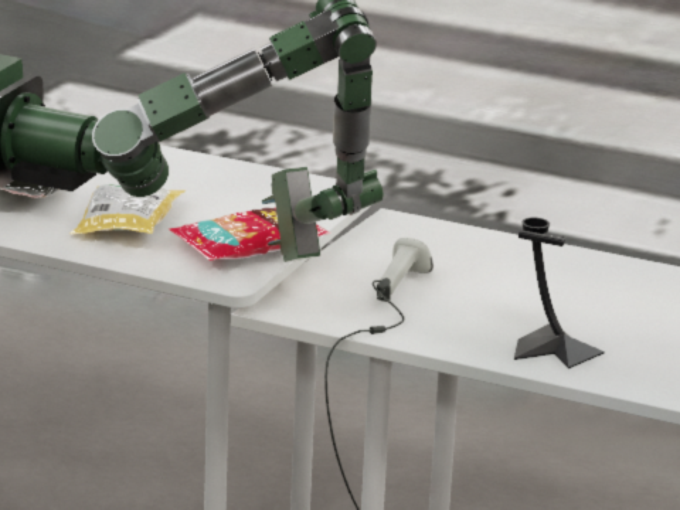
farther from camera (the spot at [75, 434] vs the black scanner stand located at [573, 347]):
the spot at [75, 434]
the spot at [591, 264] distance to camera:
4.07 meters
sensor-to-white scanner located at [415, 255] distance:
3.95 meters
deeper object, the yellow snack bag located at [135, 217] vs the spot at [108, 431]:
the spot at [108, 431]
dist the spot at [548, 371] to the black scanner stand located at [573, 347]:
0.08 meters
